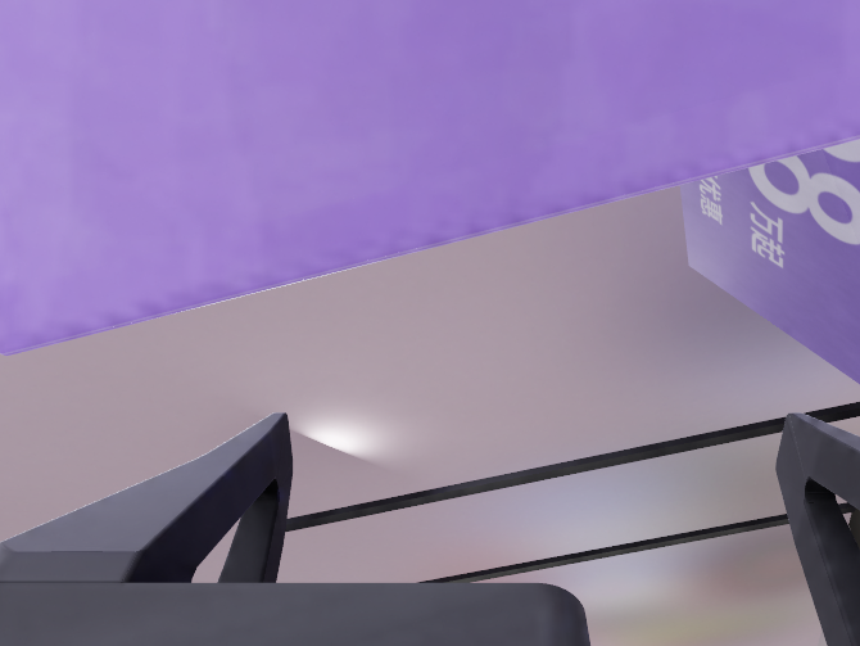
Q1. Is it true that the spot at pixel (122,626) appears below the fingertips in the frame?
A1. yes

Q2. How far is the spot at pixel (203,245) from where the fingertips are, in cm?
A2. 9.8 centimeters

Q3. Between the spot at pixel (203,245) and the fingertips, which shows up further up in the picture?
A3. the spot at pixel (203,245)

